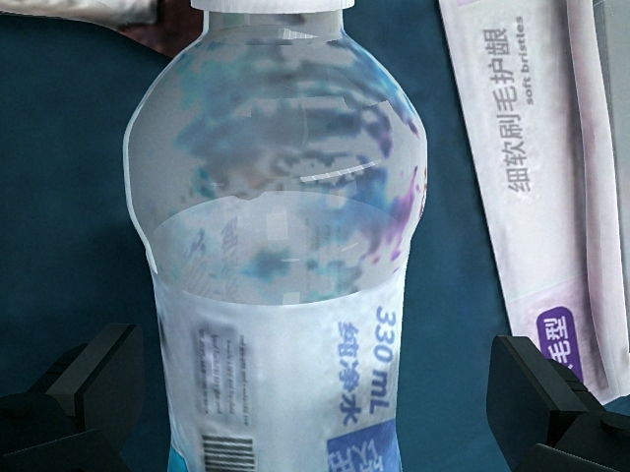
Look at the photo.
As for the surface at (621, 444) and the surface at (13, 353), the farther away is the surface at (13, 353).
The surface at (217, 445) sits 14 cm from the camera.
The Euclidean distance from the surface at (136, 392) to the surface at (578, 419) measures 9 cm.
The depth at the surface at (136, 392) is 14 cm.
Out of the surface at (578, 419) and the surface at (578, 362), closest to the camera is the surface at (578, 419).
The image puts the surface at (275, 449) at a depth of 13 cm.
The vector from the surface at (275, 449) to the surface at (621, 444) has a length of 6 cm.
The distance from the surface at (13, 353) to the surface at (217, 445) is 6 cm.
